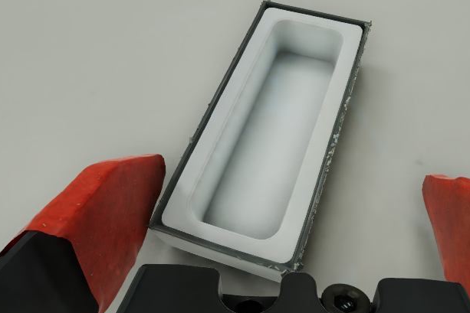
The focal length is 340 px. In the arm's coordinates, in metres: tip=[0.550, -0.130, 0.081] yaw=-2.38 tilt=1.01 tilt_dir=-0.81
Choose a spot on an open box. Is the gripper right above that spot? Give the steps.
Open box: pixel (308, 60)
Going straight down, the gripper lands at: (291, 184)
Error right in the image ≈ 0.006 m
Error up in the image ≈ 0.062 m
Image right, in the arm's axes = (cos(yaw), sin(yaw)) = (cos(-2.38), sin(-2.38)) = (-0.724, -0.690)
Image up, in the arm's axes = (-sin(yaw), cos(yaw)) = (0.690, -0.724)
Move = error right × image right + error up × image up = 0.006 × (-0.724, -0.690) + 0.062 × (0.690, -0.724) = (0.038, -0.049) m
New position = tip + move = (0.550, -0.130) + (0.038, -0.049) = (0.588, -0.179) m
Length of the move = √(0.038² + (-0.049)²) = 0.062 m
Lined up (within 0.02 m)? 0.062 ≥ 0.02, so no
